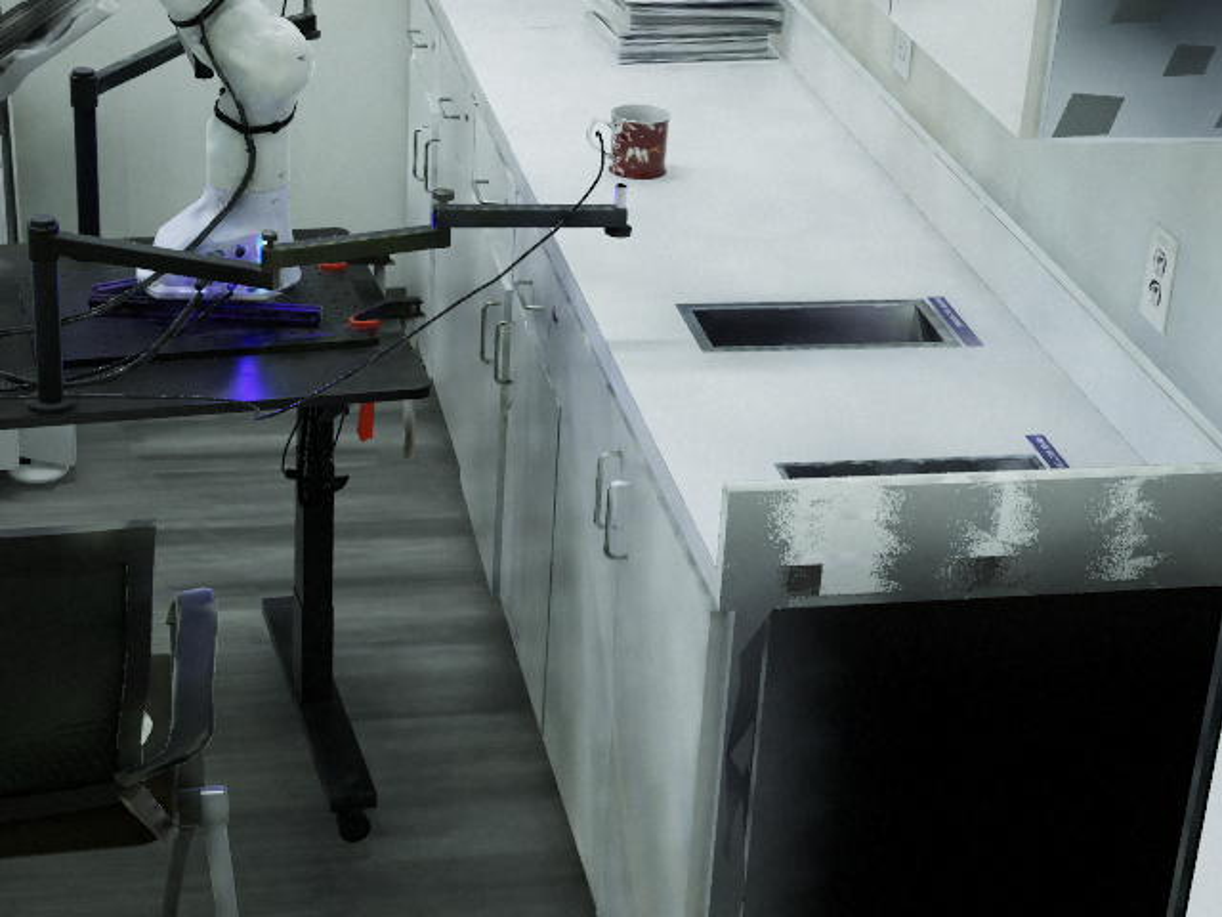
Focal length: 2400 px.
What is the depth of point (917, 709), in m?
2.672
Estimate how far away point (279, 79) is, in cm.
312.9
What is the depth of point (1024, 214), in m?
3.283
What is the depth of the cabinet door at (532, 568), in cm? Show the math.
Actual size ~ 61.6 cm
Edge pixels: (526, 321), (536, 723)
Size in pixels = sqrt((536 - 526)**2 + (723 - 321)**2) = 402 px
Distance from the camera = focal length * actual size / size in pixels = 2400 * 61.6 / 402 = 367.8 cm
